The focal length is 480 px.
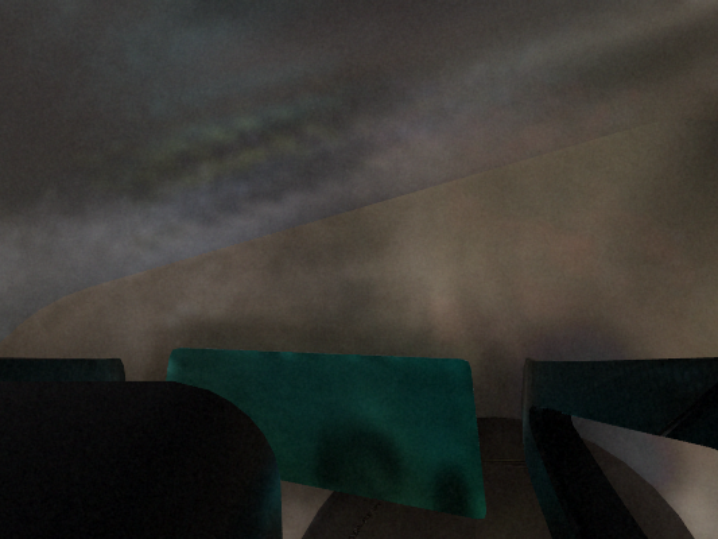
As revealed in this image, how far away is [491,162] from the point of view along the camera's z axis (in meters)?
0.126

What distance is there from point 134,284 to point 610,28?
135 mm

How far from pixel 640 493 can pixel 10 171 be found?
0.161 meters

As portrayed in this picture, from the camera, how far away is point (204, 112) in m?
0.110

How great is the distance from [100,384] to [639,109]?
14.5 centimetres

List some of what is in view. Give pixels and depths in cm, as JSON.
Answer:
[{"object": "green rectangular block", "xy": [337, 408], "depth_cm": 10.3}]

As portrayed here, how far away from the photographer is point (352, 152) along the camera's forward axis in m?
0.123

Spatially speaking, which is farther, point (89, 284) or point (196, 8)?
point (89, 284)

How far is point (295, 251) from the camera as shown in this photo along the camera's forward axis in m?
0.121

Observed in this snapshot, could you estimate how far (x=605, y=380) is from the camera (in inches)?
2.69

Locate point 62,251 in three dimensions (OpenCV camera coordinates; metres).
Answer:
(-0.073, -0.004, 0.119)

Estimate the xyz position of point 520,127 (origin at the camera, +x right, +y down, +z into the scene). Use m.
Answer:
(0.042, -0.037, 0.127)

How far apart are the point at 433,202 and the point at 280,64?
4.9 centimetres

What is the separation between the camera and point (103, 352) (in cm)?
11.6

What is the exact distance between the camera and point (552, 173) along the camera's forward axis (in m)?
0.126

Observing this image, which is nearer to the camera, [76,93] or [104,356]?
[76,93]

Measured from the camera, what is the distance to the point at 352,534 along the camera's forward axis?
115 mm

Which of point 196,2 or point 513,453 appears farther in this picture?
point 513,453
